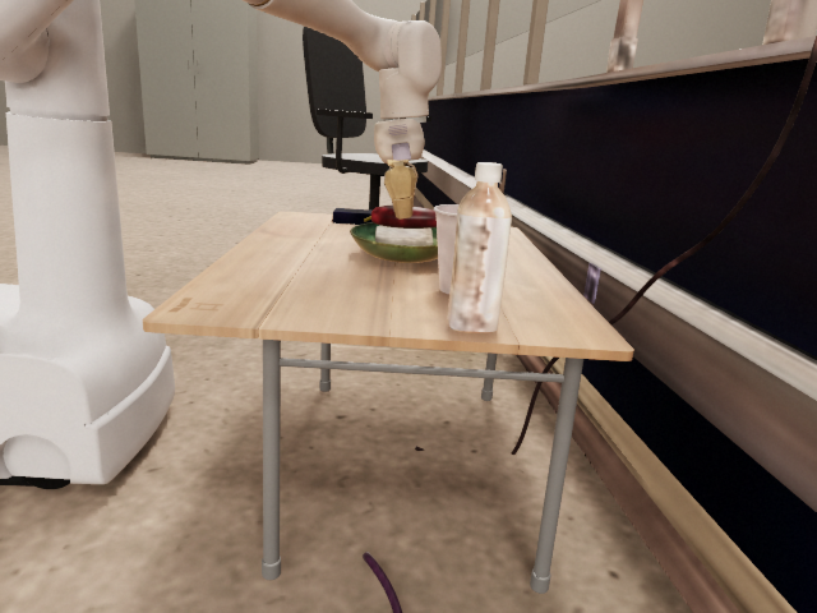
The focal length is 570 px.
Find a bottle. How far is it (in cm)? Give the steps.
Position in the image: (478, 304)
Edges: (473, 333), (487, 182)
Apparent span = √((487 - 473)² + (333 - 182)²) = 152 px
Physical span ≈ 18.4 cm
Distance from the camera = focal length × physical span / apparent span = 570 × 18.4 / 152 = 69.0 cm
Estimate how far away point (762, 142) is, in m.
0.922
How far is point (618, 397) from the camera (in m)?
1.371
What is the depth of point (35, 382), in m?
0.968
